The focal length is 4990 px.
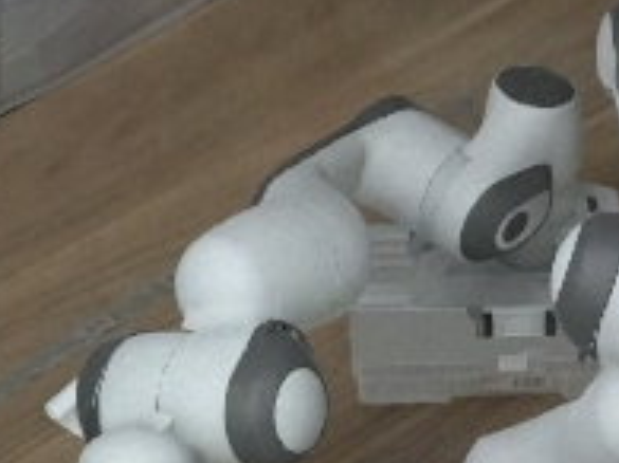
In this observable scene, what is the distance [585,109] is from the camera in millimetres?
4802

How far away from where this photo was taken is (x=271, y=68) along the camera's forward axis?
4832 millimetres

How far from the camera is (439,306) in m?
4.442

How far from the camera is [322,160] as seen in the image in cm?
422.2

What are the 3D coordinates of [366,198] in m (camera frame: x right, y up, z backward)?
(0.049, 0.029, -4.307)

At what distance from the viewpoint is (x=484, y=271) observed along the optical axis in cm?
442.0

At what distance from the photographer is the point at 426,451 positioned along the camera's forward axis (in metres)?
4.581

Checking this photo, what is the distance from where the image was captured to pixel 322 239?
13.307 ft

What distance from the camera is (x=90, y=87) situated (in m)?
4.821

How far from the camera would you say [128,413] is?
3986mm
